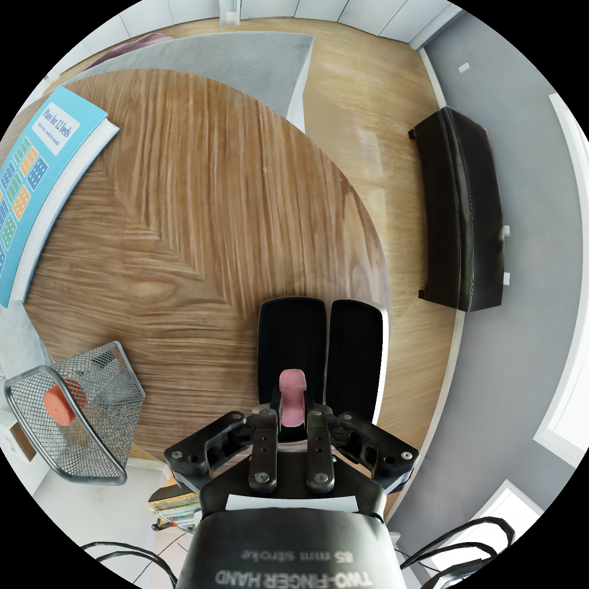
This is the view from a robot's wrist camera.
So is the glasses case at (x=358, y=375) further from the camera than 5 in, would you say?
[A] Yes
[B] No
A
Is the blue book at (x=73, y=164) set back farther from the camera than the wire mesh container at (x=115, y=399)?
[A] Yes
[B] No
B
how about point (x=440, y=272), is it farther than 19 in from the camera
[A] Yes
[B] No
A
From where this photo was taken, how far away is point (x=399, y=277)?
[A] 53 in
[B] 11 in
[C] 32 in
[D] 19 in
A
So is point (x=102, y=288) further from the camera than 10 in, would you say?
[A] No
[B] Yes
A
what depth is point (x=377, y=224) at
[A] 50 in
[B] 24 in
A
Along the viewing direction, how far away is point (x=256, y=199)?
[A] 28 in
[B] 8 in
[C] 15 in
B
